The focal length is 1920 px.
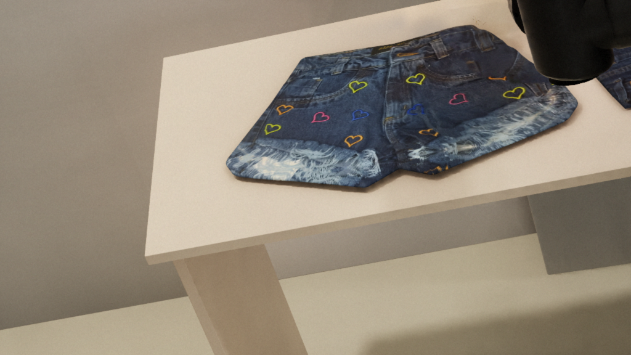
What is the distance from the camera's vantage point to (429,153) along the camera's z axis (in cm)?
258.5

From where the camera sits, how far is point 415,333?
3404mm

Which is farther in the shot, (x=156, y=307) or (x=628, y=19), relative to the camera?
(x=156, y=307)

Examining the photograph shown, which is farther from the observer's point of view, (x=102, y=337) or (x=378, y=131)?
(x=102, y=337)

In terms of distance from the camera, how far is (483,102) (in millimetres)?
2629

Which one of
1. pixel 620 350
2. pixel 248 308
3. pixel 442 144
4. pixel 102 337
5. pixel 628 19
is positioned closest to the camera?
pixel 628 19

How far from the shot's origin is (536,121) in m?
2.582

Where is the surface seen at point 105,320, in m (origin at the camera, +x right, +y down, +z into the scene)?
(-0.397, 0.271, 3.629)

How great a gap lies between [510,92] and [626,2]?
0.634m

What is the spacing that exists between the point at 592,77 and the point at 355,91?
704 mm

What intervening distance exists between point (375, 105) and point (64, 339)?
3.833 feet

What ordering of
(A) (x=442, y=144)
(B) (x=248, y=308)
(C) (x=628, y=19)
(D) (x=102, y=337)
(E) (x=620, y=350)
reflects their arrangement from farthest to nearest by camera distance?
(D) (x=102, y=337)
(E) (x=620, y=350)
(B) (x=248, y=308)
(A) (x=442, y=144)
(C) (x=628, y=19)

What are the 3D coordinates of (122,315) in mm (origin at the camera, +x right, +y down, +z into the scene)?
(-366, 262, 3627)

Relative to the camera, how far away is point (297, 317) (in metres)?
3.505

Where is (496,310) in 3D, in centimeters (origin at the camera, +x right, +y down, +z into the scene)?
(32.0, 23.6, 339.2)

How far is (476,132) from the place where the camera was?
2593mm

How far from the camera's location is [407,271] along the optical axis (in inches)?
138.50

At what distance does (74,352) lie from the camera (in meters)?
3.589

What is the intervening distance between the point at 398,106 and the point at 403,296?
2.858 feet

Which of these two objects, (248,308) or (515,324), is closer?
(248,308)

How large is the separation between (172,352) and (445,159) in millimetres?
1105

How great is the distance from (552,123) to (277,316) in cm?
76.8

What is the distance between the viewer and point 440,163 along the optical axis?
256.7 centimetres
